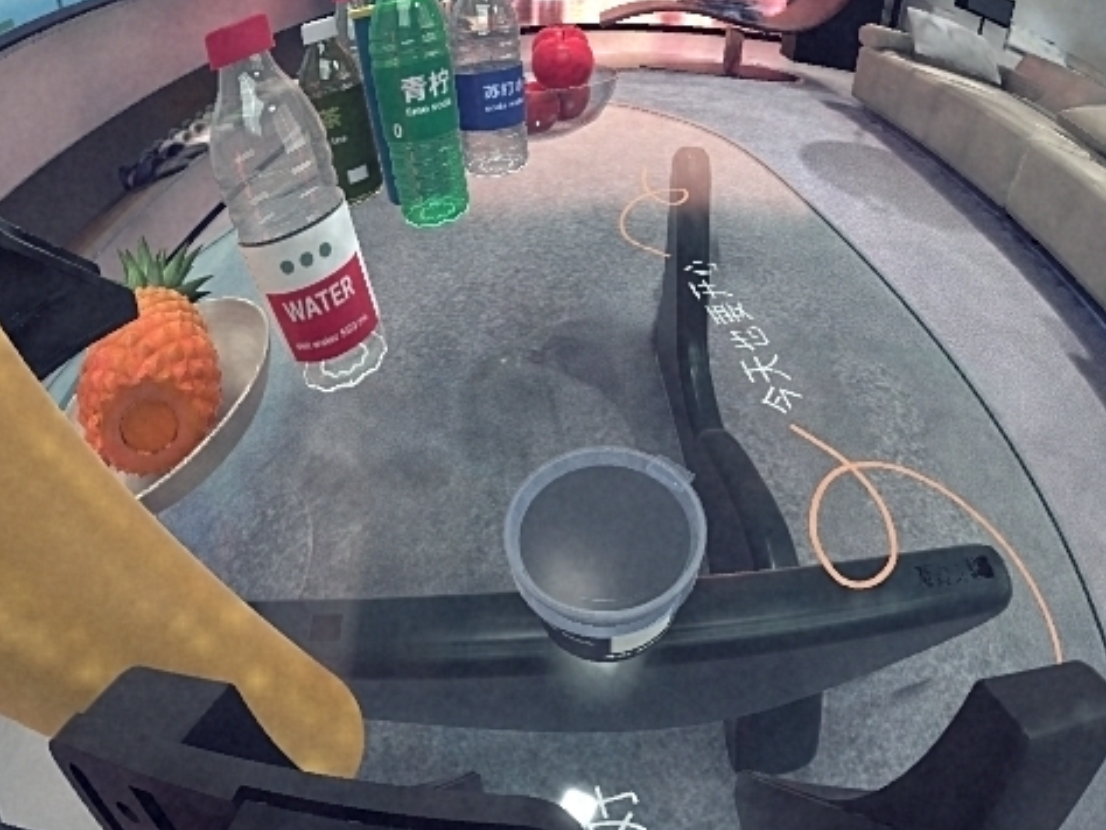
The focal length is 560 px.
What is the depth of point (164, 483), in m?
0.225
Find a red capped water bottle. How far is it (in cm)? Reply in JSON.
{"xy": [337, 332], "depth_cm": 27.4}
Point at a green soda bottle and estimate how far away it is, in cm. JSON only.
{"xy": [404, 71], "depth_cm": 30.5}
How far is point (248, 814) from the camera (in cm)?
3.5
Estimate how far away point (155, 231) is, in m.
1.084
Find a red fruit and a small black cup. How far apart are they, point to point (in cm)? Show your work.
Red fruit: at (551, 61), depth ~ 44.9 cm
Small black cup: at (614, 509), depth ~ 19.2 cm
Difference in the image plane ~ 45.5 cm
Depth difference = 44.9 - 19.2 = 25.7 cm
Straight-line distance = sqrt(difference in the image plane**2 + depth difference**2) = sqrt(45.5**2 + 25.7**2) = 52.3 cm
